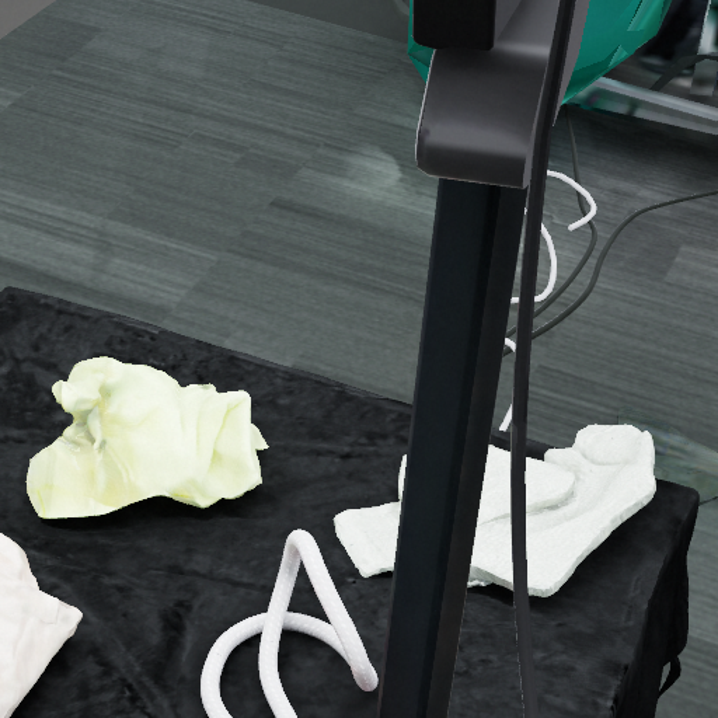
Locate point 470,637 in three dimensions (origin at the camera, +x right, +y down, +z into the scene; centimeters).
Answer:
(7.7, 19.3, 122.5)

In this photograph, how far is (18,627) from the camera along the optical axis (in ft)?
3.741

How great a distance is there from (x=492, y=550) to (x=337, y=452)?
0.174 m

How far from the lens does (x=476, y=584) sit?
125.4 centimetres

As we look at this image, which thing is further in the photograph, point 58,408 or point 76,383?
point 58,408

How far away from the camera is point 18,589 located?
1.155 metres

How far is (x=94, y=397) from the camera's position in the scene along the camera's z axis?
1.255m

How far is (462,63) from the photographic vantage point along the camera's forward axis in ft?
1.636

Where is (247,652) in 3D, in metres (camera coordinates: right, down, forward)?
(-0.076, 0.200, 1.203)

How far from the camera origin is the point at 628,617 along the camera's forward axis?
1.257m

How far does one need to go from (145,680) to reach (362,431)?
0.314 m

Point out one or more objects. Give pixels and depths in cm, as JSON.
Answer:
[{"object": "yellow-green cloth", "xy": [187, 438], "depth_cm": 129.6}, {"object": "white rope", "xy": [292, 556], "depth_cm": 117.3}]

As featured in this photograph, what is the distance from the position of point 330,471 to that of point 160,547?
15.6 cm

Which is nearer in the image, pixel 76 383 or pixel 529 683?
pixel 529 683

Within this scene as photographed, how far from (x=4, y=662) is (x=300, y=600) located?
22.3 centimetres

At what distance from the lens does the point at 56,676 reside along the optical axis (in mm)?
1174

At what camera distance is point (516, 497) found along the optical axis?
416 mm
